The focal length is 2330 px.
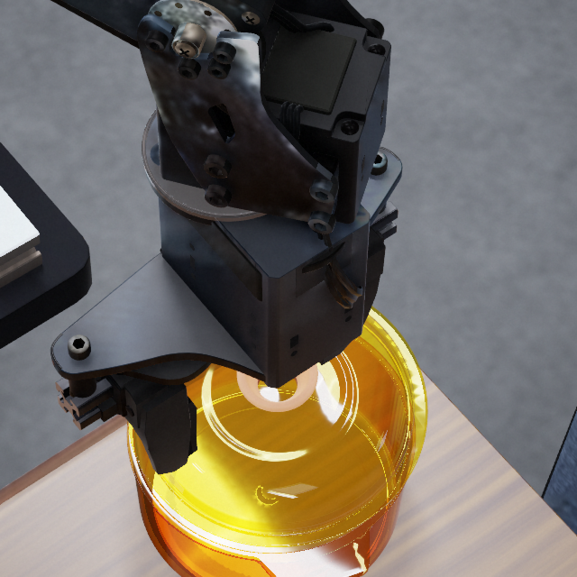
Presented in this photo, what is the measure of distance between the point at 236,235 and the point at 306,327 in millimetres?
34

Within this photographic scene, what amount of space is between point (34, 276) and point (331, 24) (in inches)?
12.41

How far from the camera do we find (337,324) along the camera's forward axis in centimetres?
55.5

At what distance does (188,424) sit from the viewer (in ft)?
1.947

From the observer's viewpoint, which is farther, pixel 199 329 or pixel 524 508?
pixel 524 508

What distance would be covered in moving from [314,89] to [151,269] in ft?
0.299

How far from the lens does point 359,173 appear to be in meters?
0.511

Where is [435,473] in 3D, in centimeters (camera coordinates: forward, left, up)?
(71.9, -4.5, -5.7)

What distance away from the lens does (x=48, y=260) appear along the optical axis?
2.654 feet

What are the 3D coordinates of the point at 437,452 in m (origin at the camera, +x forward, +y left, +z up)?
(0.723, -0.046, -0.051)

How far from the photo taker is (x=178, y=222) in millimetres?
551

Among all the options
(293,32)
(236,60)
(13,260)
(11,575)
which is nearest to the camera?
(236,60)

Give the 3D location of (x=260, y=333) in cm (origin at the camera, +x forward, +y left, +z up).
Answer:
(54.4, 0.7, -1.0)

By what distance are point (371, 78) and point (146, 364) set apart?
0.329ft

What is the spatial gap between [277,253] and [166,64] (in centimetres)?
6.0

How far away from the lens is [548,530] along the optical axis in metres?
0.709

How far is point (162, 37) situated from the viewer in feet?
1.554

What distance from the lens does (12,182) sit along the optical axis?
82.7 cm

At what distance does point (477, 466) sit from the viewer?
2.365 ft

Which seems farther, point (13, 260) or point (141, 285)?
point (13, 260)

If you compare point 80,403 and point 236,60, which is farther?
point 80,403

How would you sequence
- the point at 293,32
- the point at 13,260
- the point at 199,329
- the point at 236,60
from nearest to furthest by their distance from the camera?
the point at 236,60 < the point at 293,32 < the point at 199,329 < the point at 13,260

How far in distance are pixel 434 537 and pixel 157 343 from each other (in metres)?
0.175
